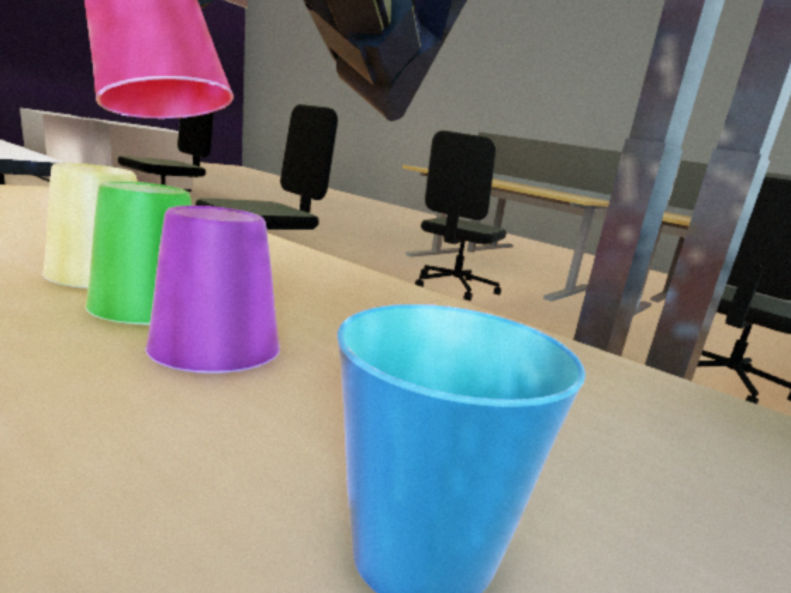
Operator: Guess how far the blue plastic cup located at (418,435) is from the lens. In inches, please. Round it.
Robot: 5 inches
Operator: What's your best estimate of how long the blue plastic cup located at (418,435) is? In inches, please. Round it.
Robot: 4 inches
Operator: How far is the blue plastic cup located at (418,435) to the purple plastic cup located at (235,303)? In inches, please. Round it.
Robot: 8 inches
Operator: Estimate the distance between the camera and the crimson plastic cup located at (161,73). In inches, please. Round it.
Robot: 11 inches
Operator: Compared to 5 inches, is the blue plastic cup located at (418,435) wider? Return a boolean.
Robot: False
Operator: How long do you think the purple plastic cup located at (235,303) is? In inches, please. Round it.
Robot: 4 inches
